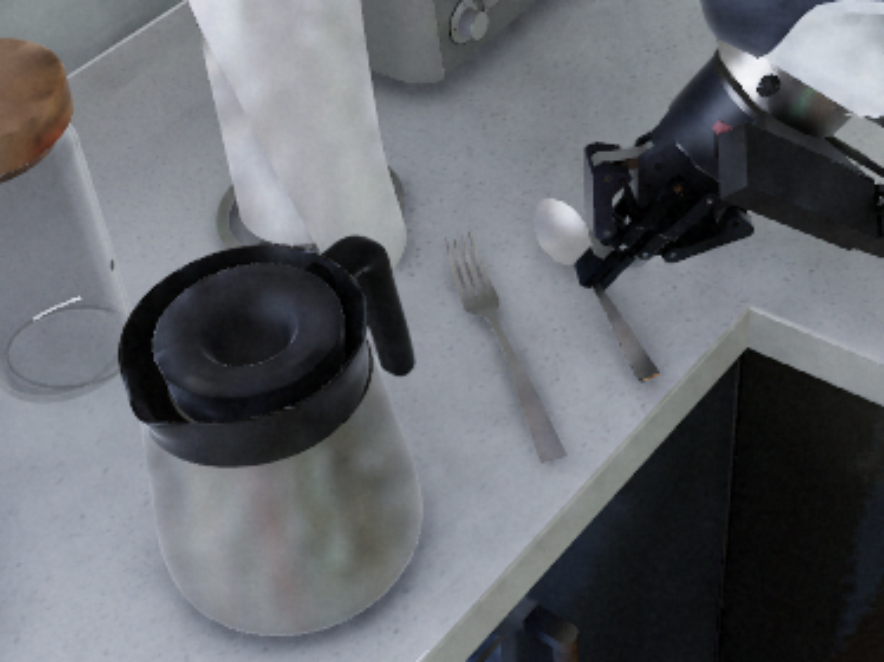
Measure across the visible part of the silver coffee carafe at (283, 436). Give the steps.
Actual span ≈ 21.4 cm
Edges: (241, 246), (327, 628)
Apparent span = √((327 − 241)² + (628 − 246)²) = 392 px
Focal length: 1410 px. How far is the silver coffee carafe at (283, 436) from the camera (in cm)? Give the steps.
Distance from the camera = focal length × actual span ÷ apparent span = 1410 × 21.4 ÷ 392 = 77.0 cm
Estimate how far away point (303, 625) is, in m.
0.768
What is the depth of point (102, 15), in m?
1.243
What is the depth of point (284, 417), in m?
0.678
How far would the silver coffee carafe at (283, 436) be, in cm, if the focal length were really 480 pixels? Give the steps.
Distance from the camera = focal length × actual span ÷ apparent span = 480 × 21.4 ÷ 392 = 26.2 cm
